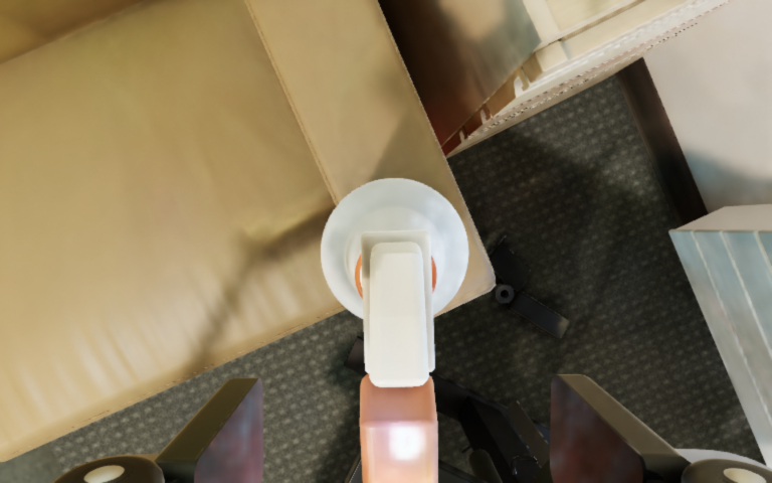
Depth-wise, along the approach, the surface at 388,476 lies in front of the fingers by 0.6 inches.
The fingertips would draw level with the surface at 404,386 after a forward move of 0.8 inches.
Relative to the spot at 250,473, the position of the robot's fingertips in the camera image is higher.
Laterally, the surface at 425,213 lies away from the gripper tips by 0.7 inches right.
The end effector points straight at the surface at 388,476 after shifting 0.1 inches left and 0.8 inches down.
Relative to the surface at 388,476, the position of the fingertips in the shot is higher.
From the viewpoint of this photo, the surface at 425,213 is 10.3 inches away.
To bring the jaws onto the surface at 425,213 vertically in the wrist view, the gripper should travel 1.8 inches up.
